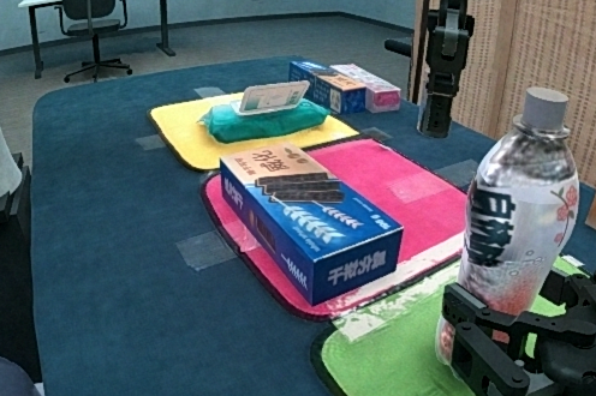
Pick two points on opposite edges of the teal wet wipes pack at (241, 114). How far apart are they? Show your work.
Real size ≈ 19.7 cm
Opposite edges: (197, 121), (317, 104)
Apparent size = √((317 - 197)² + (121 - 104)²) = 121 px
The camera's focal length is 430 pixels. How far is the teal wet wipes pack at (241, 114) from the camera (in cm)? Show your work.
Distance from the camera = focal length × real size / apparent size = 430 × 19.7 / 121 = 70.0 cm
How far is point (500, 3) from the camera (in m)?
1.198
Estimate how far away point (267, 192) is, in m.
0.418
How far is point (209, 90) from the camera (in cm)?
88.3
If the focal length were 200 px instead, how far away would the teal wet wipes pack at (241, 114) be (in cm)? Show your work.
Distance from the camera = focal length × real size / apparent size = 200 × 19.7 / 121 = 32.6 cm
